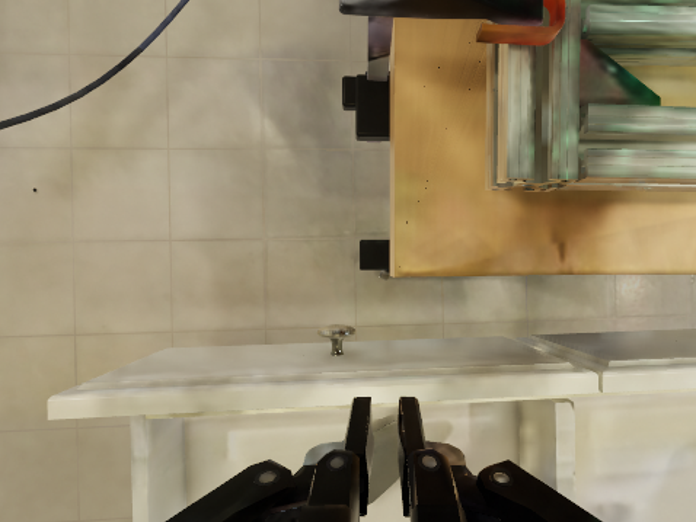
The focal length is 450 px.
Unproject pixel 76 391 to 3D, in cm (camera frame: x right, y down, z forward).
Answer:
(-16.2, 7.9, 28.5)

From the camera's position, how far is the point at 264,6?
1153mm

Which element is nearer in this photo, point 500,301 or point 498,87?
point 498,87

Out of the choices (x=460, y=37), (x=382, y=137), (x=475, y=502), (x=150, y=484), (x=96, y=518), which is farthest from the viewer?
(x=96, y=518)

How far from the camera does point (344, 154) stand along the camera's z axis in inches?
45.06

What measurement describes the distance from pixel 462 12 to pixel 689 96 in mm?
163

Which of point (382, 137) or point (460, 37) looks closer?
point (460, 37)

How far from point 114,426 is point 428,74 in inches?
46.16

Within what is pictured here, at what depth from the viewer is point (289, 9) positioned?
3.782 feet

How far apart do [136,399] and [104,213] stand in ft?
3.260

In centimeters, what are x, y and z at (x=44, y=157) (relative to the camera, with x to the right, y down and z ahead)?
(-71.1, -24.4, 114.4)

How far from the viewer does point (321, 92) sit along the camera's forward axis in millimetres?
1148

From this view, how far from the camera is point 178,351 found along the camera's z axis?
403mm

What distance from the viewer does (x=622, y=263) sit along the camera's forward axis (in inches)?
10.14

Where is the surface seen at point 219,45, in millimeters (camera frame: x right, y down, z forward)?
(-309, -527, 1151)

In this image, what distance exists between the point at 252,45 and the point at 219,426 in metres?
1.015

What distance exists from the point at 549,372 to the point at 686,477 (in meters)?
0.265

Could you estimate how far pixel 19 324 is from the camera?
1.135 metres

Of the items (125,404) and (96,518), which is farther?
(96,518)

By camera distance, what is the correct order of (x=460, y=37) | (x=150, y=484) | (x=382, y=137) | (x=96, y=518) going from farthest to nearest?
(x=96, y=518)
(x=150, y=484)
(x=382, y=137)
(x=460, y=37)

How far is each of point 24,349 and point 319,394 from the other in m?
1.138

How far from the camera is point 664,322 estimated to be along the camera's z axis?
1.134m

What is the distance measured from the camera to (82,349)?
1134 mm
